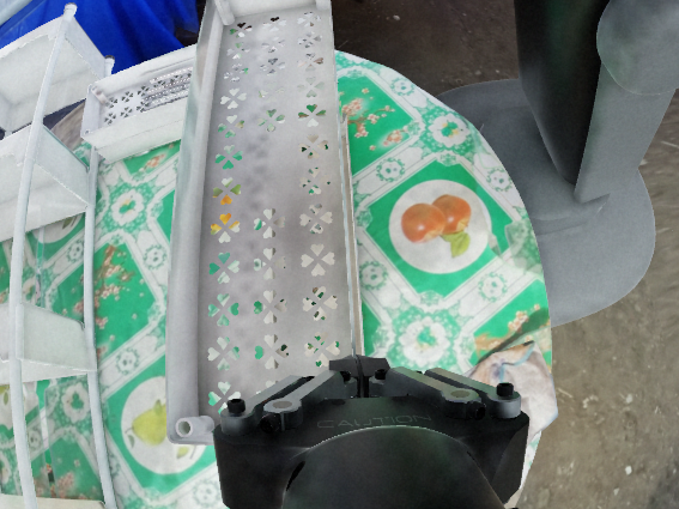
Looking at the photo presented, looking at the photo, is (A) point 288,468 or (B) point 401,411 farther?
(B) point 401,411

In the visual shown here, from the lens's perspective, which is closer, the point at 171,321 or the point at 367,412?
the point at 367,412

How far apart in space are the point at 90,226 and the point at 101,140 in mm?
116

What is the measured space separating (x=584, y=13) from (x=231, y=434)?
404mm

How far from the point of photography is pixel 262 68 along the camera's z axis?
510 millimetres

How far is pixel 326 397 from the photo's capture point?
136 millimetres

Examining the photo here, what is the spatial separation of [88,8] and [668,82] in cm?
120.3

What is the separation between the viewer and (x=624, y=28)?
0.248m

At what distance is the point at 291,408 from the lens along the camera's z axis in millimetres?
113

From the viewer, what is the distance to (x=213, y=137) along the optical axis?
0.287 metres

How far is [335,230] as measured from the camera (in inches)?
10.09

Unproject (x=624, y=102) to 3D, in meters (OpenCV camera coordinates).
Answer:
(0.309, -0.170, 0.374)

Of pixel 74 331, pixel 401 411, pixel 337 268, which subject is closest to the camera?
pixel 401 411

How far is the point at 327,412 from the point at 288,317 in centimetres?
12.1

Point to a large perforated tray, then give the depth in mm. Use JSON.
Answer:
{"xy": [186, 388], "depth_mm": 219}

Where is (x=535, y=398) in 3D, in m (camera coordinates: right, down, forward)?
(0.205, 0.147, 0.393)

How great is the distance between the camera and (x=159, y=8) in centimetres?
107.1

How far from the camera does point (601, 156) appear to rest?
0.495 metres
